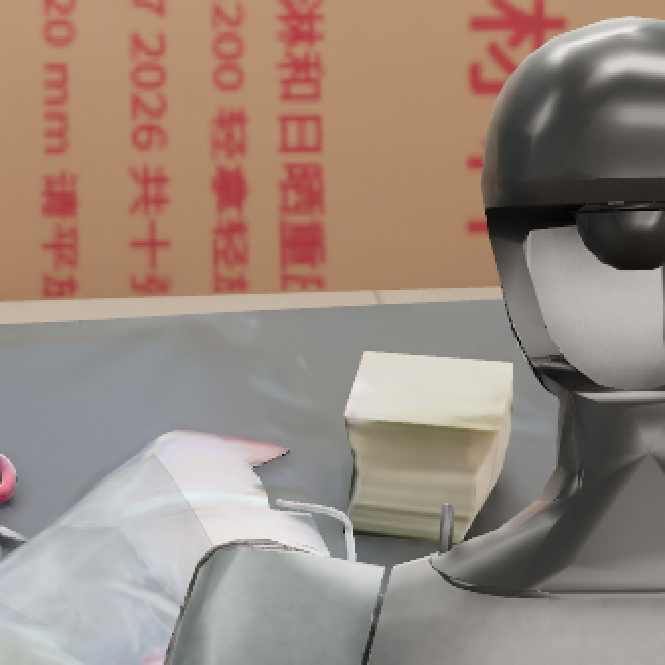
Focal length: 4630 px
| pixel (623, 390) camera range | 174 cm. |
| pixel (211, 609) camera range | 171 cm. |
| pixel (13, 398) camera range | 281 cm. |
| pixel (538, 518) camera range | 167 cm. |
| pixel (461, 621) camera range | 165 cm. |
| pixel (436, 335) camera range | 293 cm. |
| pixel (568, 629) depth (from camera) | 164 cm. |
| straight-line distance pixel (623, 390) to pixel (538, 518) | 9 cm. |
